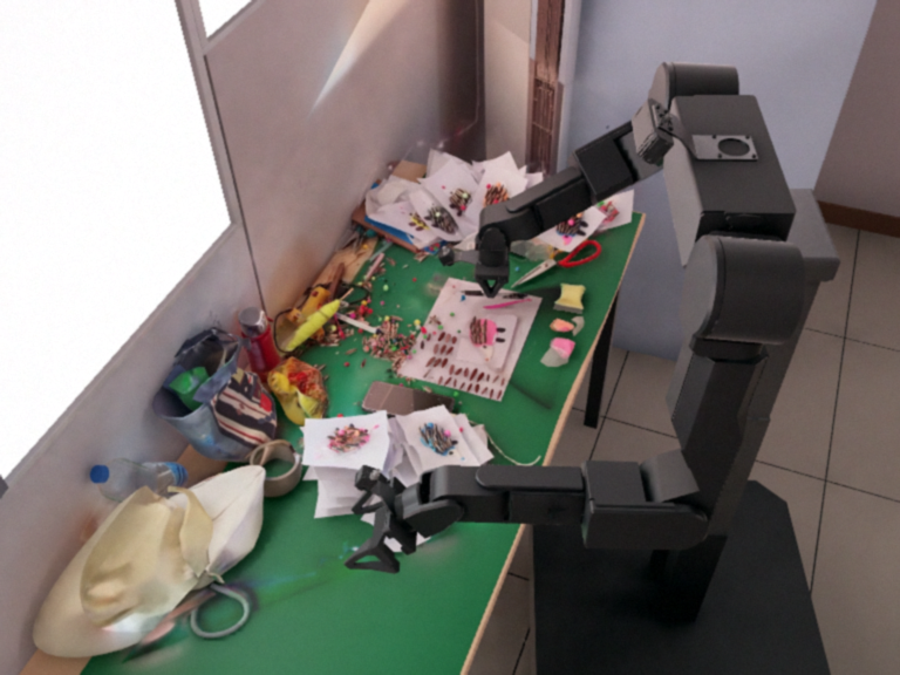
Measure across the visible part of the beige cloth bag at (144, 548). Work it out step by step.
True size: about 17.8 cm
Opposite edges: (116, 507), (180, 601)
Apparent size = sqrt((180 - 116)^2 + (601 - 507)^2) = 114 px
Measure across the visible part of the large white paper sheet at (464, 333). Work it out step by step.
True size: about 21.6 cm
Opposite edges: (426, 318), (518, 356)
Apparent size = sqrt((518 - 426)^2 + (356 - 318)^2) = 100 px
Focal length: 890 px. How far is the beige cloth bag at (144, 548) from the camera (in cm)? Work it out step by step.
Depth = focal length * true size / apparent size = 890 * 17.8 / 114 = 139.0 cm
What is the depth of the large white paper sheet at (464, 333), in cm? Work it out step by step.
Depth = focal length * true size / apparent size = 890 * 21.6 / 100 = 192.2 cm
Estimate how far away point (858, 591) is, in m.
2.242
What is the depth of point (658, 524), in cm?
121.6
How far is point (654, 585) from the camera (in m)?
1.988
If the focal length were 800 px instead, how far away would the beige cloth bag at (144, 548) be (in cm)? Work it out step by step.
Depth = focal length * true size / apparent size = 800 * 17.8 / 114 = 124.9 cm
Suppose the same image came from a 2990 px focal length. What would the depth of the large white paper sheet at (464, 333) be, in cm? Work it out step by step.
Depth = focal length * true size / apparent size = 2990 * 21.6 / 100 = 645.8 cm
